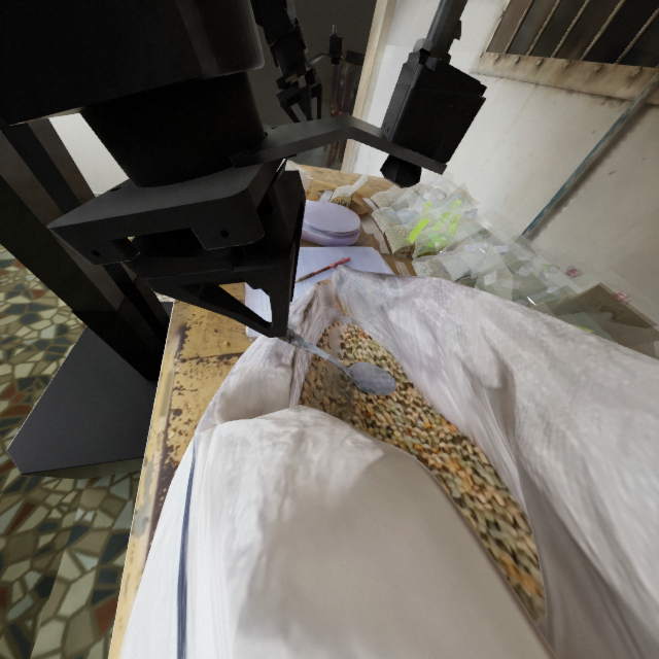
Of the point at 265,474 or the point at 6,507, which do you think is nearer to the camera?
the point at 265,474

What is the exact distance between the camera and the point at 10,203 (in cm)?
29.0

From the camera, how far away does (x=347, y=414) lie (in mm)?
219

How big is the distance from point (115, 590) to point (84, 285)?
840 millimetres

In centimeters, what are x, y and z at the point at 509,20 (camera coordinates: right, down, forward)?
(63.1, -108.6, 74.2)

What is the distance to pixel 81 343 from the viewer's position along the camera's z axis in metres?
0.74

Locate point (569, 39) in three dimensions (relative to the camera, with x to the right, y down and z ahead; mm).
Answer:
(957, -1154, 842)

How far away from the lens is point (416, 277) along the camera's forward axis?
0.21 metres

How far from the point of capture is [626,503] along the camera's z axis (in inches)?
2.91

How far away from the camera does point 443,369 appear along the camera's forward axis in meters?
0.19

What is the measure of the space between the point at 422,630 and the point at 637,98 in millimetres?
1006

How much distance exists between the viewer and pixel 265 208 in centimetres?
7.8

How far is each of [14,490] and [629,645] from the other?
4.264 ft

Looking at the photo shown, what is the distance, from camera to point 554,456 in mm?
92

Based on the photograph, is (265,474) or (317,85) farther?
(317,85)

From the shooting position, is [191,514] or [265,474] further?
[191,514]

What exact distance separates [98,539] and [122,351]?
1.940ft
